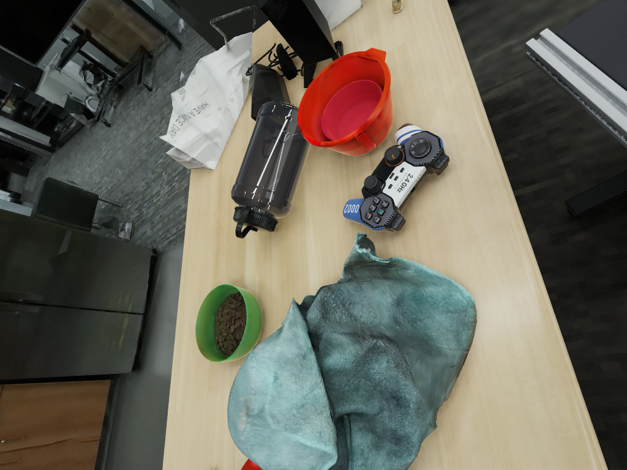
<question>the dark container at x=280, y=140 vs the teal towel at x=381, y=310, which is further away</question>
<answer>the dark container</answer>
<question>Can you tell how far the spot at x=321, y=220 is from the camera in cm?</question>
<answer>approximately 51.4cm</answer>
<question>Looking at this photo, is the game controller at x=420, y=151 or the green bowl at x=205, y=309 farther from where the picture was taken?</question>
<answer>the green bowl</answer>
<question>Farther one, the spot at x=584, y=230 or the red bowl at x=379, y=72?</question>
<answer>the spot at x=584, y=230</answer>
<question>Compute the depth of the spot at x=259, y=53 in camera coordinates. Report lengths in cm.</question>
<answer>approximately 76.2cm</answer>
